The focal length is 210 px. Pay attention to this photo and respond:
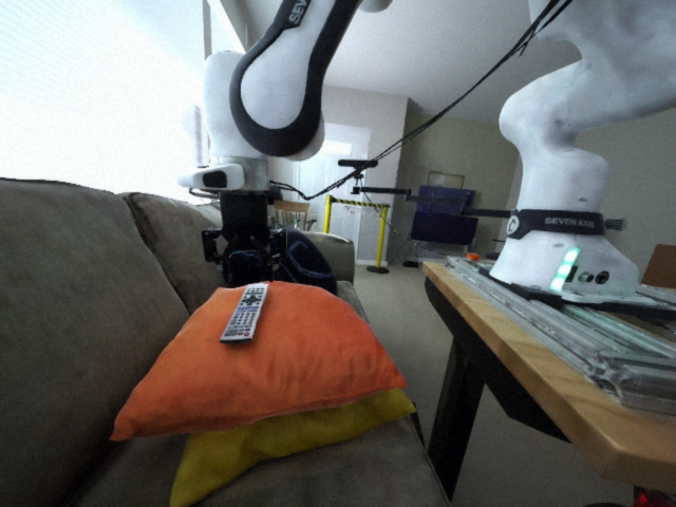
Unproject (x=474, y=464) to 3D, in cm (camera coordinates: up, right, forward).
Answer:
(-81.6, 53.0, 81.5)

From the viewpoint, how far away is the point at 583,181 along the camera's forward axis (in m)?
0.332

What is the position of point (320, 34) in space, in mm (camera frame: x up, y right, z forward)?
(215, -17, 206)

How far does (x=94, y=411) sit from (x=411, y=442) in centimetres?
54.7

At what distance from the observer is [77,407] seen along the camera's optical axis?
292 millimetres

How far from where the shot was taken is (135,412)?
0.900ft

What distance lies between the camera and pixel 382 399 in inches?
17.23

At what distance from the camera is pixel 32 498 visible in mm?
243

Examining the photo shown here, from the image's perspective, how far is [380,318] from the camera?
185.7 cm

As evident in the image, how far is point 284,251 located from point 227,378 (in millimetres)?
215

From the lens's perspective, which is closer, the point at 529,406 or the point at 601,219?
the point at 529,406

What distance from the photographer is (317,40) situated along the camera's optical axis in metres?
0.207

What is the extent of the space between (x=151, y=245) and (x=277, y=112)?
0.600 m

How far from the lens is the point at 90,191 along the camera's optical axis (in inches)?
18.21

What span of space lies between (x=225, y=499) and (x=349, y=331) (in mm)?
302

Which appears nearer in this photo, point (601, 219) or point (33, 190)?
point (601, 219)
